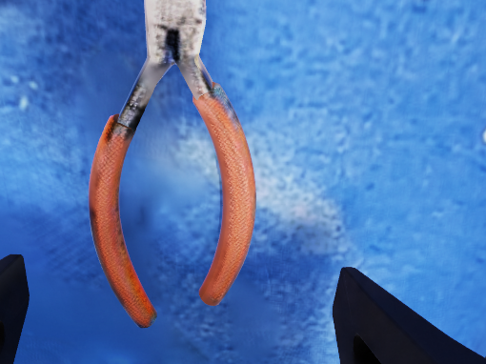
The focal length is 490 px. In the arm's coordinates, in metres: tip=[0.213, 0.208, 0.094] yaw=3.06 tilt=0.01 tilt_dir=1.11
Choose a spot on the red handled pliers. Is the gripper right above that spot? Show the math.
Red handled pliers: at (183, 35)
Going straight down, the gripper lands at: (186, 191)
Gap right in the image: about -0.002 m
Gap up in the image: about 0.049 m
Image right, in the arm's axes = (cos(yaw), sin(yaw)) = (cos(3.06), sin(3.06)) = (-0.997, 0.082)
Image up, in the arm's axes = (-sin(yaw), cos(yaw)) = (-0.082, -0.997)
Move = gap right * image right + gap up * image up = -0.002 * (-0.997, 0.082) + 0.049 * (-0.082, -0.997) = (-0.002, -0.049) m
New position = tip + move = (0.213, 0.208) + (-0.002, -0.049) = (0.211, 0.159) m
Distance to move = sqrt((-0.002)^2 + (-0.049)^2) = 0.049 m
Lined up (within 0.02 m)? 0.049 >= 0.02, so no
